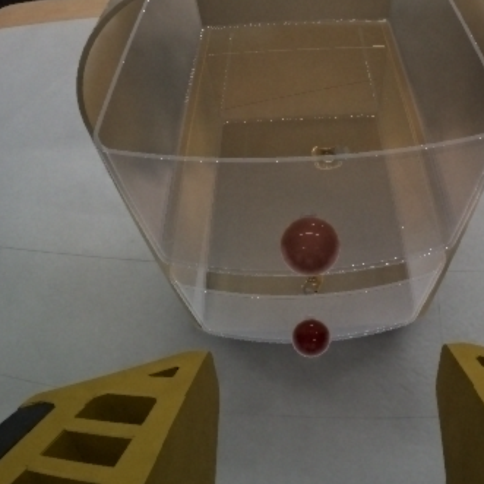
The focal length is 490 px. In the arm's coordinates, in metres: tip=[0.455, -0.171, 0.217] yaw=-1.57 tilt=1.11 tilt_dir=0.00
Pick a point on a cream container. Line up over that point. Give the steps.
Cream container: at (271, 69)
Where the gripper would land: (322, 458)
Error right in the image ≈ -0.023 m
Error up in the image ≈ 0.171 m
Image right, in the arm's axes = (cos(yaw), sin(yaw)) = (cos(-1.57), sin(-1.57)) = (0.001, -1.000)
Image up, in the arm's axes = (-sin(yaw), cos(yaw)) = (1.000, 0.001)
Move = error right · image right + error up · image up = -0.023 · (0.001, -1.000) + 0.171 · (1.000, 0.001) = (0.171, 0.023) m
Goal = tip + move = (0.455, -0.171) + (0.171, 0.023) = (0.626, -0.148) m
Length of the move = √(0.171² + 0.023²) = 0.173 m
Lined up before the move (within 0.02 m)? 0.173 ≥ 0.02, so no
